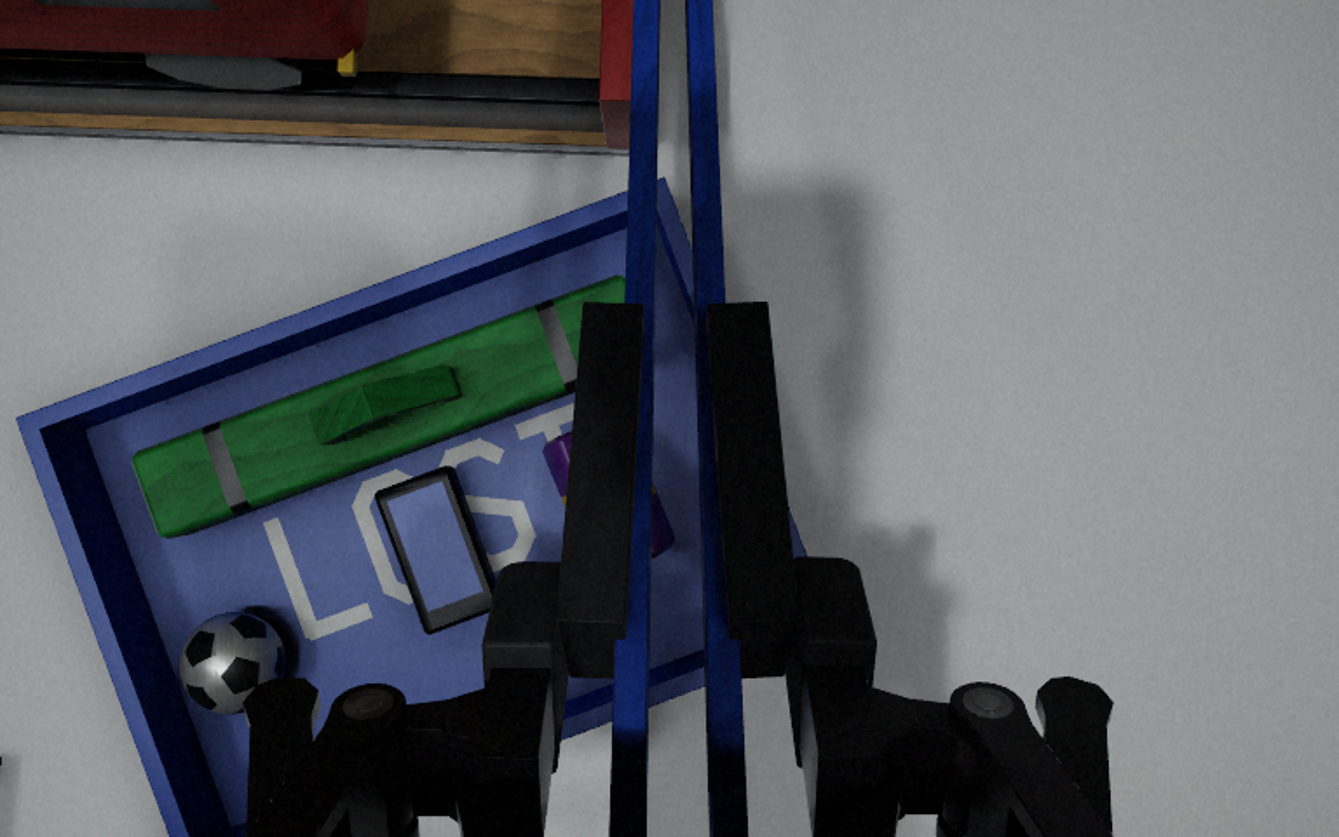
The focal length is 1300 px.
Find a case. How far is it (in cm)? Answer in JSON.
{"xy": [319, 424], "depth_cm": 26.6}
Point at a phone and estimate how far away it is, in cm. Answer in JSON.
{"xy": [435, 544], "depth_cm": 28.8}
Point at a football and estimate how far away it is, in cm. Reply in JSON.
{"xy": [239, 663], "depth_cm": 27.5}
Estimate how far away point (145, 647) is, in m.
0.285
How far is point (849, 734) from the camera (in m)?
0.134
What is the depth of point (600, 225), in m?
0.282
